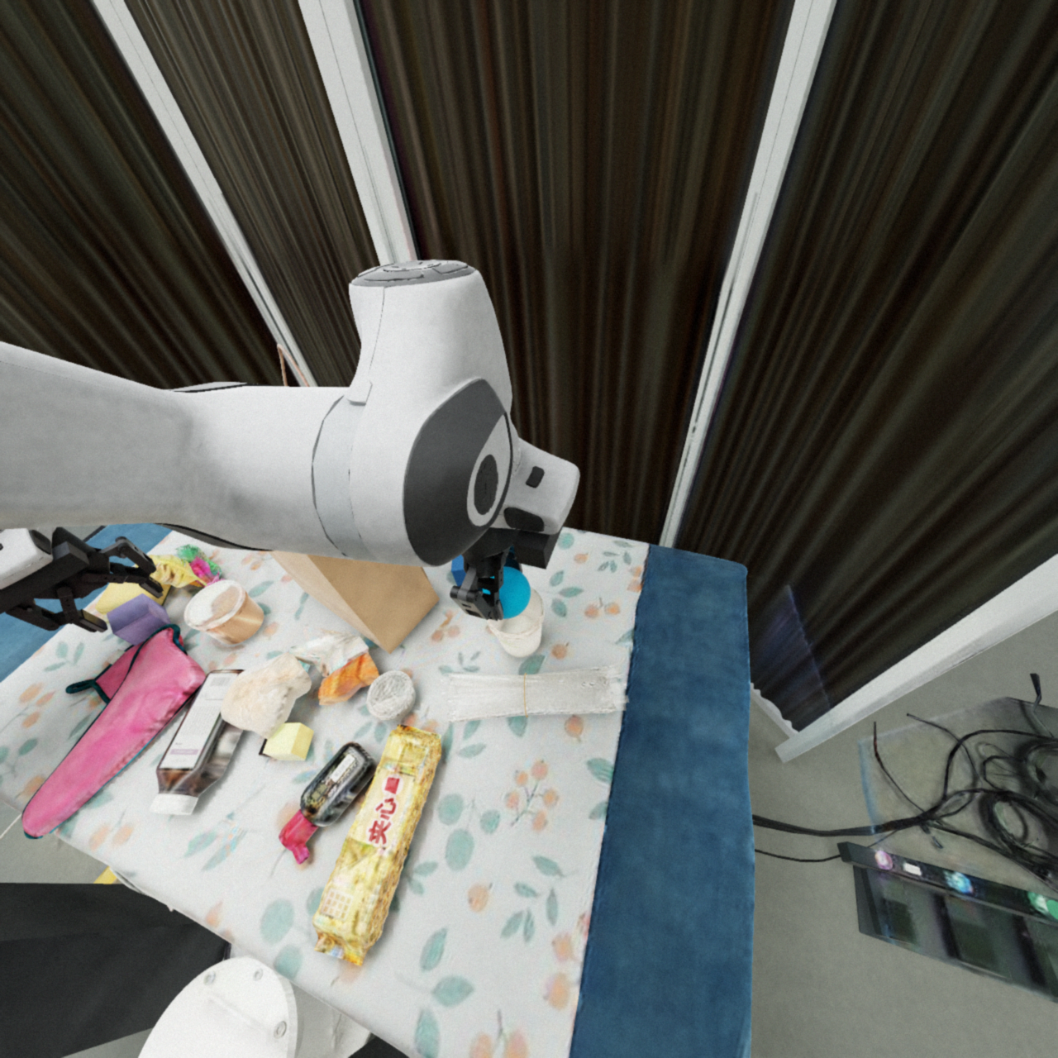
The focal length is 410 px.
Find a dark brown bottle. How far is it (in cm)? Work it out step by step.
Pixel: (205, 755)
Opposite edges: (181, 721), (234, 749)
Span in pixels = sqrt((234 - 181)^2 + (749 - 721)^2) = 60 px
Real span: about 7.1 cm
Depth = focal length * real span / span in pixels = 410 * 7.1 / 60 = 48.5 cm
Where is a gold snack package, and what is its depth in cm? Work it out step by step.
Pixel: (374, 833)
Opposite edges: (348, 832), (407, 852)
Span in pixels = sqrt((407 - 348)^2 + (852 - 832)^2) = 62 px
Real span: about 6.3 cm
Depth = focal length * real span / span in pixels = 410 * 6.3 / 62 = 41.7 cm
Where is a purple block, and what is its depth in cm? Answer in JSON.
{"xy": [134, 625], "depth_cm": 60.2}
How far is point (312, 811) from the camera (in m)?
0.437
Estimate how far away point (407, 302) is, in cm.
20.3
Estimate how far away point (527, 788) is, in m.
0.458
